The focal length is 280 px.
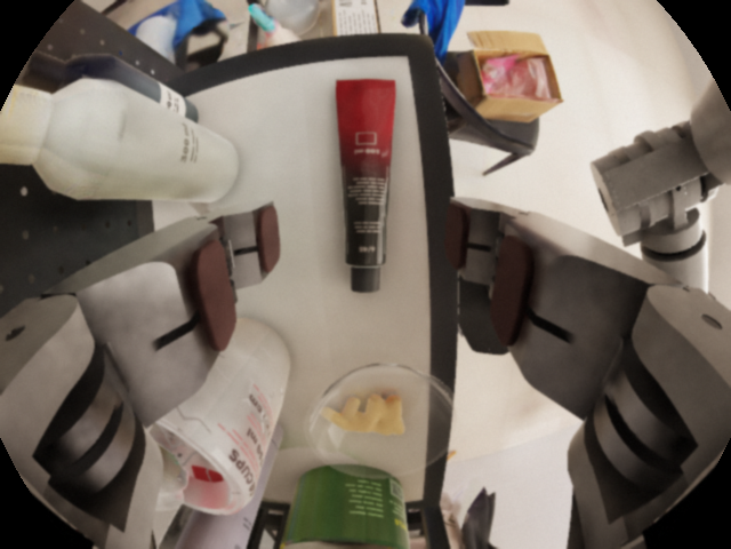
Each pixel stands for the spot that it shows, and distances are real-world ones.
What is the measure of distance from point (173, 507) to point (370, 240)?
21.7 cm

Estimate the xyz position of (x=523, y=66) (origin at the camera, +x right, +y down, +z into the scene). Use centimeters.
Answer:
(42.9, -56.2, 51.0)

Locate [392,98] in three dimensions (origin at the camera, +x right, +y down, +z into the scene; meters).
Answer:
(0.020, -0.132, 0.177)

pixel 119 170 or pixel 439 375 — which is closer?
pixel 119 170

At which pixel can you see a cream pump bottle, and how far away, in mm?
(104, 137), 64 mm

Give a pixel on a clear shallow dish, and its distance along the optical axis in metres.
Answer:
(392, 429), 0.230 metres

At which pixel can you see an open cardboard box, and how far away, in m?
[515, 106], 0.586 m

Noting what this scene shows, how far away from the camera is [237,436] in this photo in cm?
10.7

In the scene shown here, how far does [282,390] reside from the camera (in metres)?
0.182

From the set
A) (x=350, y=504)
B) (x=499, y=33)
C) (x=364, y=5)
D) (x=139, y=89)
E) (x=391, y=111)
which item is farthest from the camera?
(x=499, y=33)

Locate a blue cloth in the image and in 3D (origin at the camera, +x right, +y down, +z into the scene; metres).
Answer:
[175, 38], at (-0.366, -0.454, 0.297)

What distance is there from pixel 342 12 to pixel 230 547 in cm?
67.4

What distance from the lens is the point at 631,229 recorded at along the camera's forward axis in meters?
0.219

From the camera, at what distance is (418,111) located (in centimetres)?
19.1

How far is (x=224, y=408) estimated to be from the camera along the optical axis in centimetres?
11.3

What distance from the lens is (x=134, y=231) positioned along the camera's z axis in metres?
0.199

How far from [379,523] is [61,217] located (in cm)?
37.5

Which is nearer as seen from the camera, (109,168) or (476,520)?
(109,168)

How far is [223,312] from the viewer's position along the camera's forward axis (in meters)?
0.072

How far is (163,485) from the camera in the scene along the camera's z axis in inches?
3.44

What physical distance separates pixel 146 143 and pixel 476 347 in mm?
1167
